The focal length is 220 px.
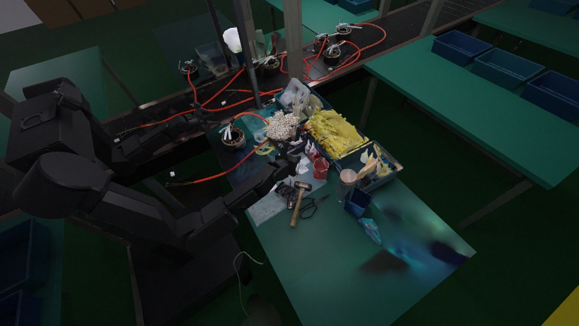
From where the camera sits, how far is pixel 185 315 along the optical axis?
51.86 inches

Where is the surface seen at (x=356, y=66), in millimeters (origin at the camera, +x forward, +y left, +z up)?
(1574, -475, 684)

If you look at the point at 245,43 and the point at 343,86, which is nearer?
the point at 245,43

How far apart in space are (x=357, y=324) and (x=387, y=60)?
5.267 feet

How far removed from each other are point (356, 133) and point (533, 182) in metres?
0.899

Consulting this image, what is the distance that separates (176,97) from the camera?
151.6cm

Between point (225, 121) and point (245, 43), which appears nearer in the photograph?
point (245, 43)

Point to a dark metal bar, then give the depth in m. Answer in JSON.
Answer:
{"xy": [246, 55], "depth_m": 1.109}

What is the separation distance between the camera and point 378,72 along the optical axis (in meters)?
1.515

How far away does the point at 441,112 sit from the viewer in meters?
1.258

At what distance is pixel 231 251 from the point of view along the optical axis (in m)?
1.397

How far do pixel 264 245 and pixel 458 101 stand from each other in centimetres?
135.7

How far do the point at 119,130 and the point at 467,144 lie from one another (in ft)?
8.464

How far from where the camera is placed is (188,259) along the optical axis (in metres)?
1.364

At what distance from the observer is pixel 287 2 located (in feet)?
3.262

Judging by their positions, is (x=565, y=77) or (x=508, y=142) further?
(x=565, y=77)

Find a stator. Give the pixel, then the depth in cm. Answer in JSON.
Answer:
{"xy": [272, 70], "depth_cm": 154.0}

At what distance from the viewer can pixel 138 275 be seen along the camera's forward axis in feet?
4.442

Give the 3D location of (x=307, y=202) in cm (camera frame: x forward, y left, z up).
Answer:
(99.4, -8.3, -17.8)
